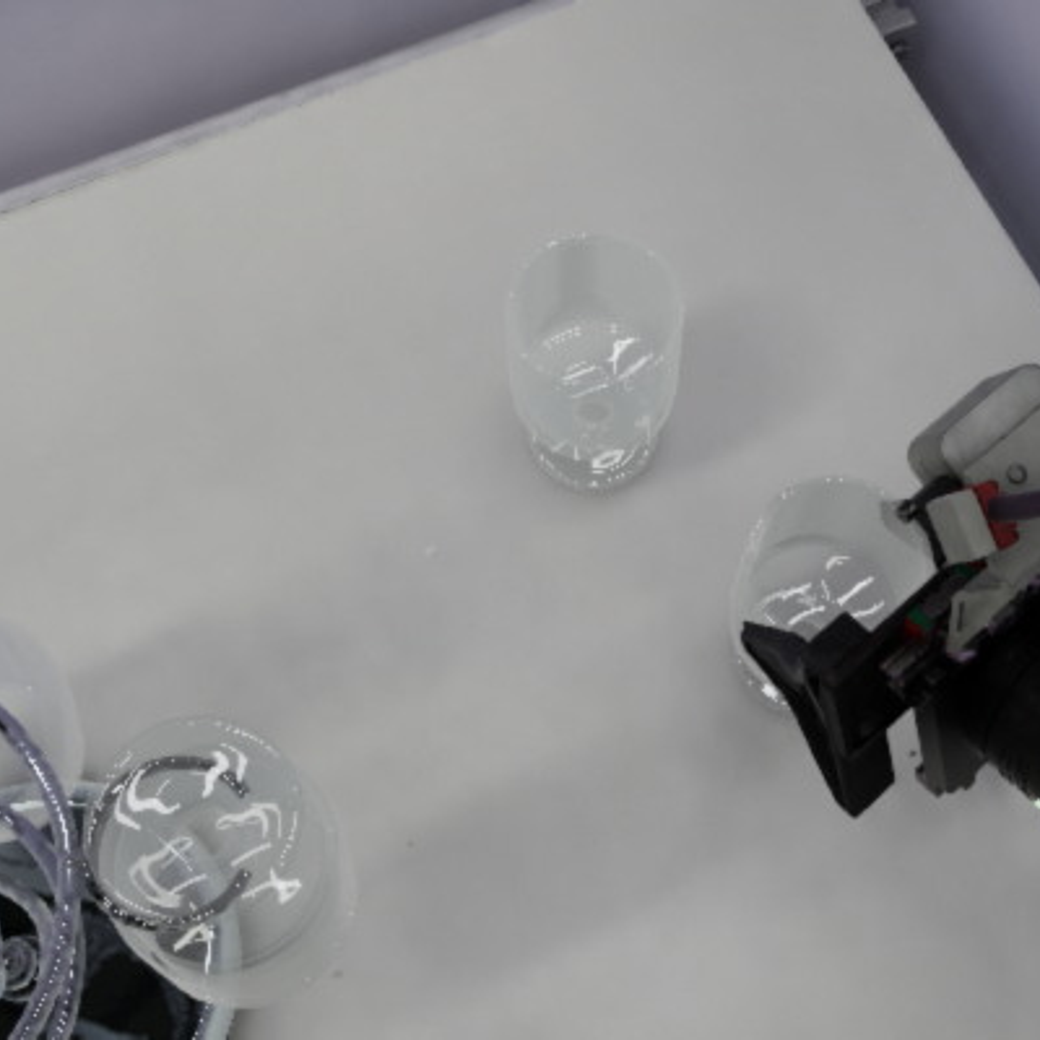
[request] Ignore everything else; how wide is the clear wine glass @ x=599, y=422? I need it in m. No need to be exact.
[reply] Around 0.06m, I'd say.
[request] From where this photo was taken, how far away is the clear wine glass @ x=599, y=422? I need it in m. No need to be exact.
[reply] The camera is 0.65m from the clear wine glass @ x=599, y=422.
